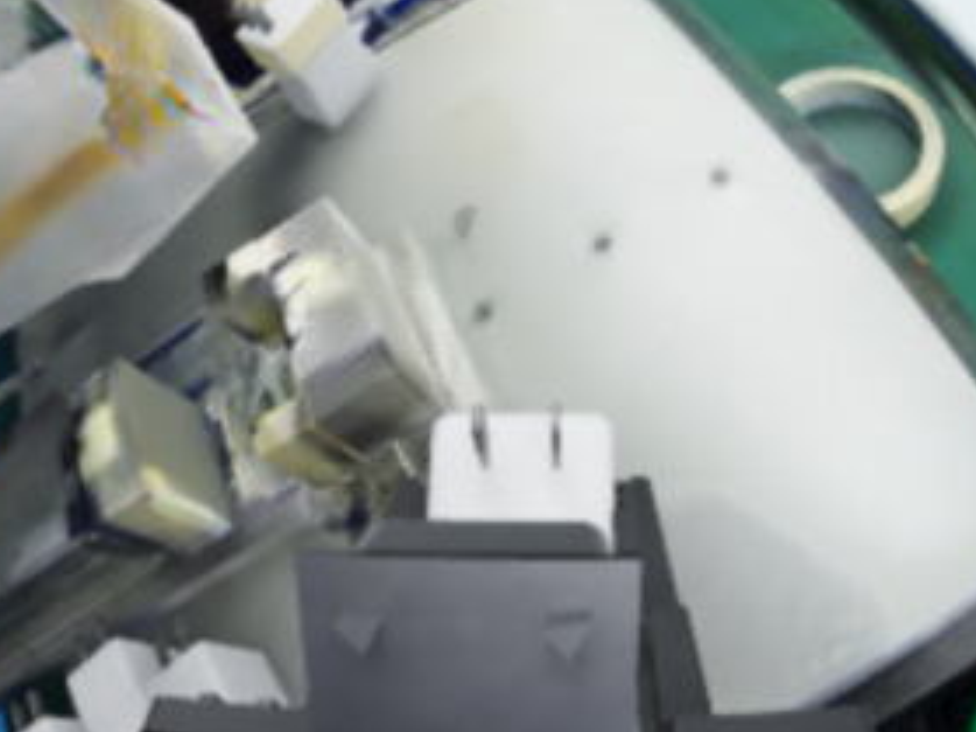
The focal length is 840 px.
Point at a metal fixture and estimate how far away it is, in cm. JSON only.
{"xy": [348, 313], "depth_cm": 27.1}
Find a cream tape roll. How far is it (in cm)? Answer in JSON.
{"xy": [806, 99], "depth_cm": 41.6}
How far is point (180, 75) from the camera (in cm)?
16.7
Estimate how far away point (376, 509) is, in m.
0.285
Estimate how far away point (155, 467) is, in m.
0.272
